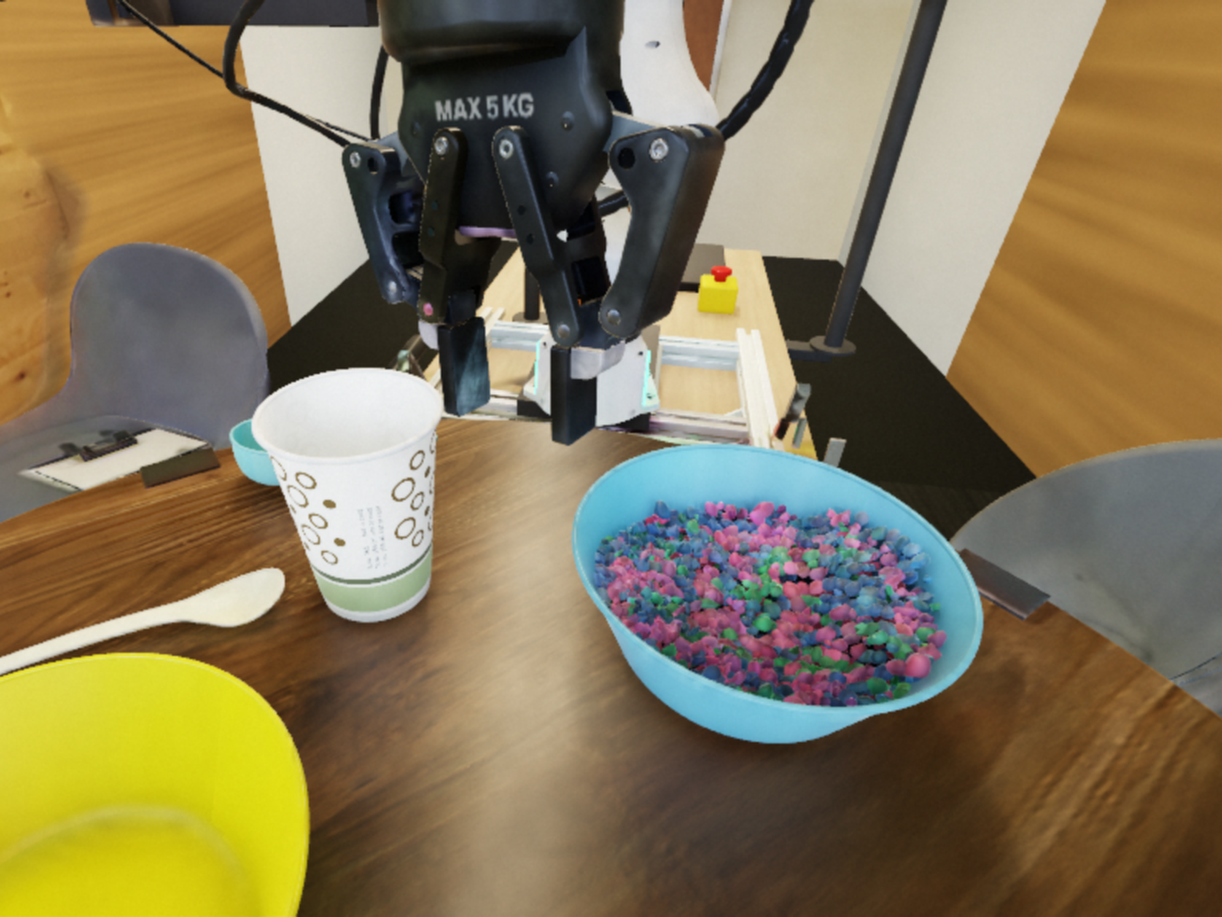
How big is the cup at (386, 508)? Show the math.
Actual span: about 12.9 cm
Endpoints: (328, 372), (424, 595)
Apparent span = sqrt((424 - 328)^2 + (595 - 372)^2) = 243 px
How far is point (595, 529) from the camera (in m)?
0.332
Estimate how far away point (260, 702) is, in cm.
22.8
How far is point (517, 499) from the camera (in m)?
0.436
